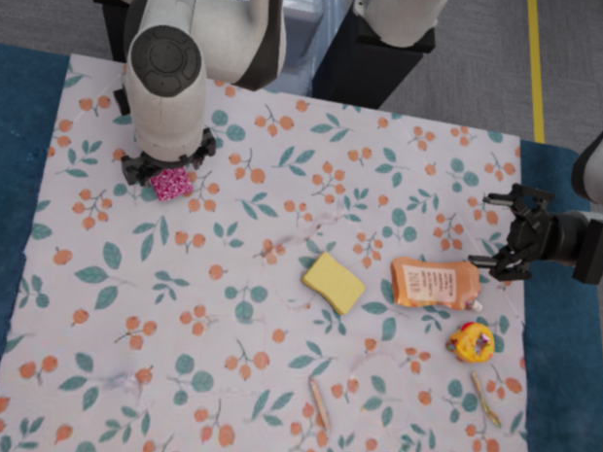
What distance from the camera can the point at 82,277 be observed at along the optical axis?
77.1 centimetres

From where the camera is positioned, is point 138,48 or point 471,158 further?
point 471,158

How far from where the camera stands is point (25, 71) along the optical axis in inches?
32.49

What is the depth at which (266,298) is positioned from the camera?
0.83 meters

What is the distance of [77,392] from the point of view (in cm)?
73.2

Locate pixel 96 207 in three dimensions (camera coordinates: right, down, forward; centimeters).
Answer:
(-33.7, -3.0, 80.1)

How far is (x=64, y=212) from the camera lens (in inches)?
30.99

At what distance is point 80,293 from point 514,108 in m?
1.88

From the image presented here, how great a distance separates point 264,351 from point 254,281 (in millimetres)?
120

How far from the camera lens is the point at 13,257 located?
0.76 m

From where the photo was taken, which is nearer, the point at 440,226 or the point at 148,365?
the point at 148,365

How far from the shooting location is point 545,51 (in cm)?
215.0

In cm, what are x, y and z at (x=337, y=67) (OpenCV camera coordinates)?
(8.7, -37.7, 116.0)

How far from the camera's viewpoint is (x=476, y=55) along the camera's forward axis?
204.6cm

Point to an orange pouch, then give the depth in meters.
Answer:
(451, 283), 0.909 meters

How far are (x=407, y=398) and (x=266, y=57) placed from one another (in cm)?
62.5

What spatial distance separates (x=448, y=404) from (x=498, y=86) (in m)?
1.58

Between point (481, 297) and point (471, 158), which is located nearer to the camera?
point (481, 297)
